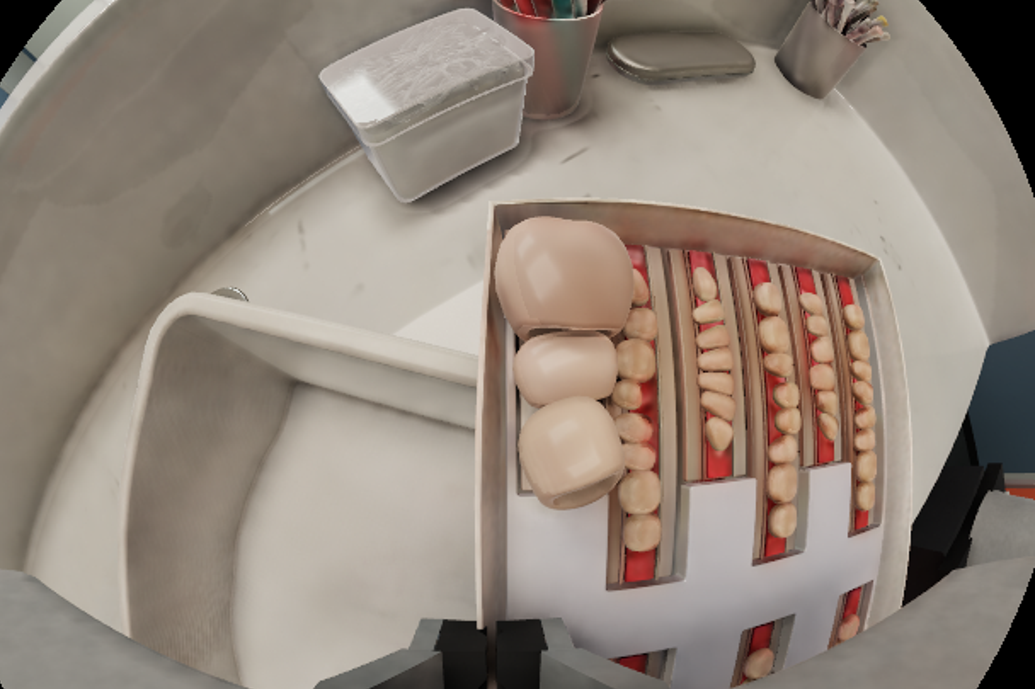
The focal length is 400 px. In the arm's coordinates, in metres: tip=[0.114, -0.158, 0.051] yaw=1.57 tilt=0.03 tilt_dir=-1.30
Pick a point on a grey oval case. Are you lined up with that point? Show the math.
Grey oval case: at (659, 48)
Going straight down, the gripper lands at: (499, 523)
Error right in the picture: about 0.143 m
Error up in the picture: about 0.364 m
Picture right, in the arm's axes = (cos(yaw), sin(yaw)) = (cos(1.57), sin(1.57)) = (0.001, 1.000)
Picture up, in the arm's axes = (-sin(yaw), cos(yaw)) = (-1.000, 0.001)
Move = error right * picture right + error up * picture up = 0.143 * (0.001, 1.000) + 0.364 * (-1.000, 0.001) = (-0.364, 0.143) m
New position = tip + move = (0.114, -0.158) + (-0.364, 0.143) = (-0.250, -0.015) m
Length of the move = sqrt((-0.364)^2 + 0.143^2) = 0.391 m
Lined up (within 0.02 m)? 0.391 >= 0.02, so no
